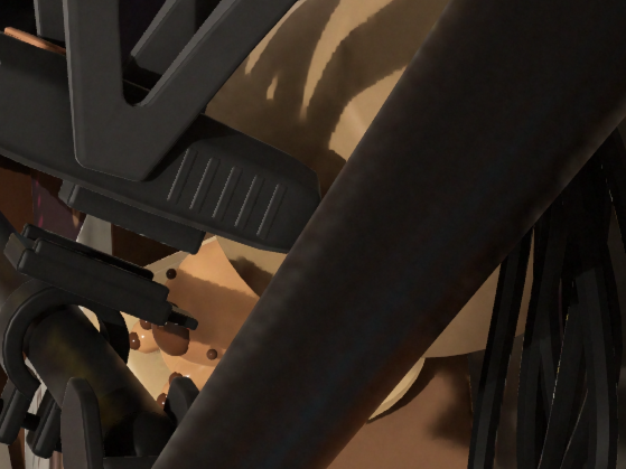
- the black clamp mount at (66, 280) depth beyond pixel (149, 439): 8cm
- the black clamp mount at (66, 280) to the black ring light stand at (390, 241) dist: 25cm
- foreground pick, the black ring light stand at (390, 241) vs pixel (0, 459): the black ring light stand at (390, 241)
